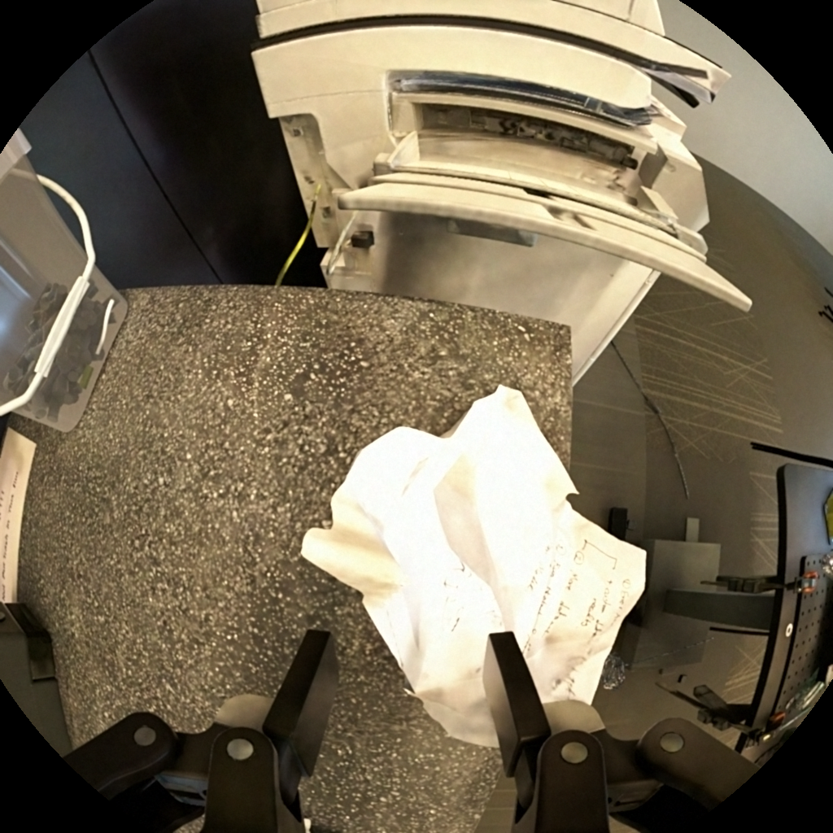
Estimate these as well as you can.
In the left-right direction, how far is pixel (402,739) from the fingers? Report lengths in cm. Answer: Left by 0.6 cm
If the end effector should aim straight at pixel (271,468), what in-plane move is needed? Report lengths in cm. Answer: Left by 8.4 cm, up by 2.9 cm
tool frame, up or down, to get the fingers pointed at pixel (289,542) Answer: Down
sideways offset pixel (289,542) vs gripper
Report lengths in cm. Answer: Left by 7.0 cm
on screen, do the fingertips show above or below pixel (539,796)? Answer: Above
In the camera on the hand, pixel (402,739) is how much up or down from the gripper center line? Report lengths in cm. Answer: Down by 11.8 cm
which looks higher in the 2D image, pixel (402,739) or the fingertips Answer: The fingertips
